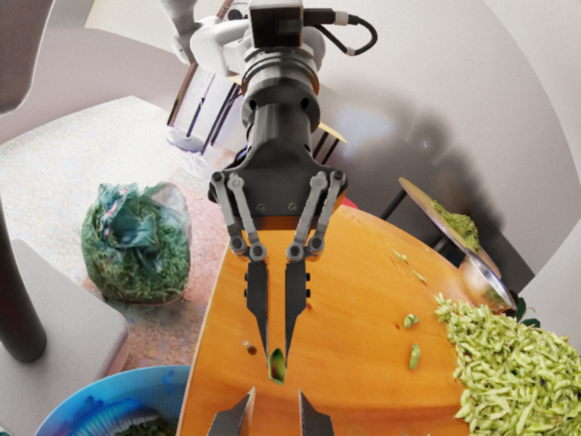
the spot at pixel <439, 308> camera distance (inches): 14.8
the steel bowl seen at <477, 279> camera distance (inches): 20.6
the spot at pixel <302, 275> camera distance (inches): 5.5
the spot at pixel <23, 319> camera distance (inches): 9.9
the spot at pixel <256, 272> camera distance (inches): 5.5
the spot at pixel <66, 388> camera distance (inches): 12.2
